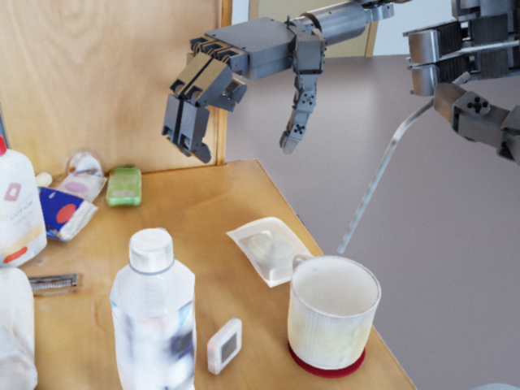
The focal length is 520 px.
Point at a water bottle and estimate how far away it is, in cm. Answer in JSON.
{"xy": [158, 351], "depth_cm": 37.7}
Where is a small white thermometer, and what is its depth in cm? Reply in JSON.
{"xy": [223, 349], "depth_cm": 50.7}
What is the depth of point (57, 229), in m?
0.666
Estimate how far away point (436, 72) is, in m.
0.423
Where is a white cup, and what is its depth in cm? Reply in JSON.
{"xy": [332, 298], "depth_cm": 57.1}
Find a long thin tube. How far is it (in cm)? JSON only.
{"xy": [345, 239], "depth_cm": 48.8}
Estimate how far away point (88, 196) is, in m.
0.746
